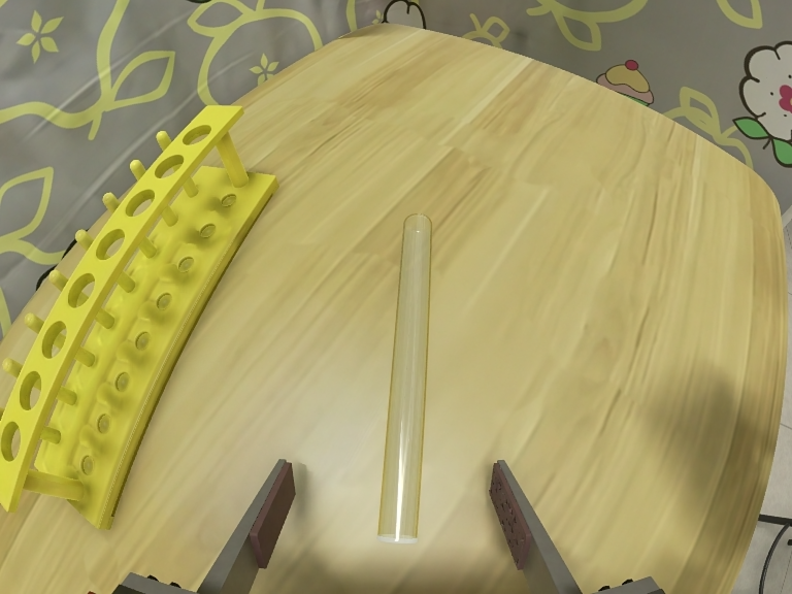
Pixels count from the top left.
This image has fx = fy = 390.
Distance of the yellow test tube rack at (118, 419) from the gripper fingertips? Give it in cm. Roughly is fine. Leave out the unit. 18
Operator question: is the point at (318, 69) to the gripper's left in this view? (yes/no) yes
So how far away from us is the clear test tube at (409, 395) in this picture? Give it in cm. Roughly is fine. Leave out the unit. 19
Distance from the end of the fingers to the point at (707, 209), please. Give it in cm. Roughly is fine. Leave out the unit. 35
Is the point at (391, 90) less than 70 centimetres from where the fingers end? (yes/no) yes
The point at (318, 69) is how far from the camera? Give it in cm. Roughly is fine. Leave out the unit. 40
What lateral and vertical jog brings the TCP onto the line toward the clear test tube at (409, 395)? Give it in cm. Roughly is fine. right 1, up 3
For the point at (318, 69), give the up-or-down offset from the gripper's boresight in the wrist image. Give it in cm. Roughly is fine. up 33
